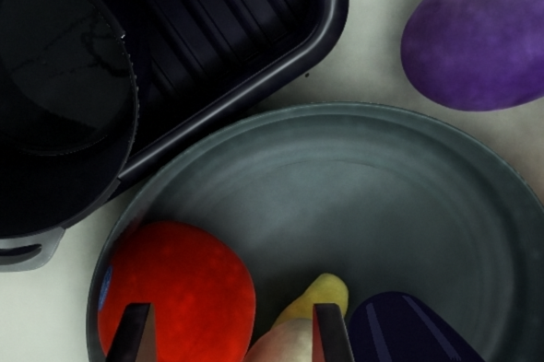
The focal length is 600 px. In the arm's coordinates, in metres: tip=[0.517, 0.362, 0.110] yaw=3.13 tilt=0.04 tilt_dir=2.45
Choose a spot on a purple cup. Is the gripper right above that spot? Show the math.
Purple cup: pixel (384, 344)
Where the gripper would land: (230, 142)
Offset right in the picture ~ 0.072 m
Offset up in the picture ~ -0.084 m
Picture right, in the arm's axes = (cos(yaw), sin(yaw)) = (cos(3.13), sin(3.13)) = (-1.000, 0.012)
Picture up, in the arm's axes = (-sin(yaw), cos(yaw)) = (-0.012, -1.000)
Move = offset right * picture right + offset up * picture up = 0.072 * (-1.000, 0.012) + (-0.084) * (-0.012, -1.000) = (-0.071, 0.085) m
New position = tip + move = (0.517, 0.362) + (-0.071, 0.085) = (0.446, 0.447) m
Distance to move = sqrt((-0.071)**2 + 0.085**2) = 0.111 m
Lined up (within 0.02 m)? 0.111 >= 0.02, so no
